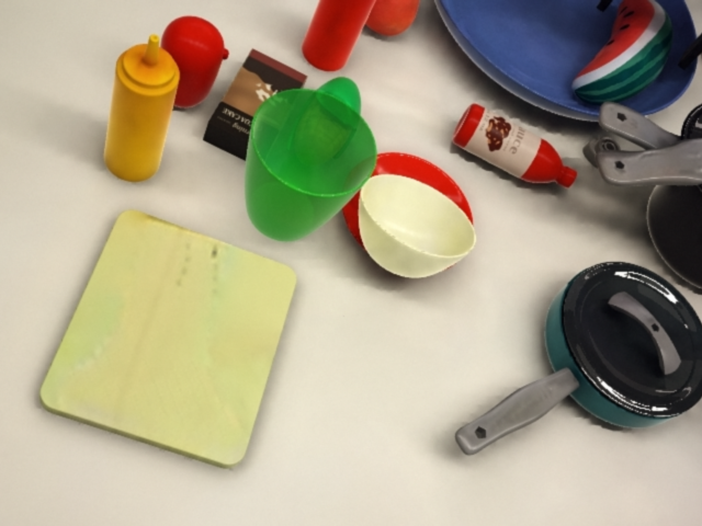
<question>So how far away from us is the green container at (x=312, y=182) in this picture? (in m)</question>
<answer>I'd estimate 0.593 meters.</answer>
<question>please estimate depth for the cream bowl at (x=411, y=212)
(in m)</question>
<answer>Around 0.604 meters.</answer>
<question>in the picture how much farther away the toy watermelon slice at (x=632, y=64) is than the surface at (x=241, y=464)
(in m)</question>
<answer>Close to 0.203 meters.</answer>
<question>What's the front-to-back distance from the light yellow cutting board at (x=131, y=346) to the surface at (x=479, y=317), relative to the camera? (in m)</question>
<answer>Depth difference is 0.096 meters.</answer>
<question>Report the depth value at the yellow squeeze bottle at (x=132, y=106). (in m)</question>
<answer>Maybe 0.501 meters.</answer>
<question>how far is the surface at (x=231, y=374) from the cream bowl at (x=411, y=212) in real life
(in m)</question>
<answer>Looks like 0.171 meters.</answer>
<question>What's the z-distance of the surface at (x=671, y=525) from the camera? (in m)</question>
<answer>The surface at (x=671, y=525) sits about 0.572 meters away.</answer>
